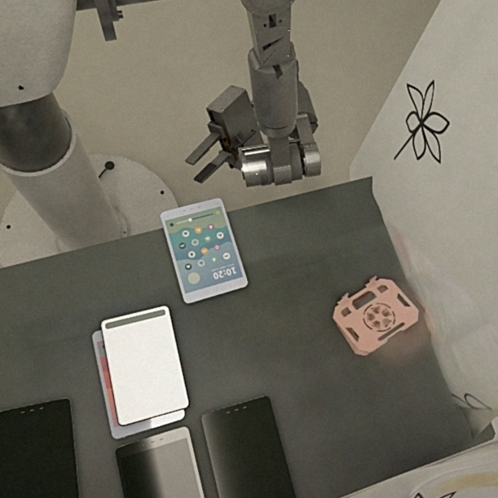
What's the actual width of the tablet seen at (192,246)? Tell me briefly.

About 133 mm.

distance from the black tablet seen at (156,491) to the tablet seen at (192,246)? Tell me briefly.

461 mm or so.

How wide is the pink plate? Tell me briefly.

Around 150 mm across.

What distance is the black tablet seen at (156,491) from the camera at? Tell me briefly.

Looks like 1013 mm.

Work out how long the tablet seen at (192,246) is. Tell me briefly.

Around 202 mm long.

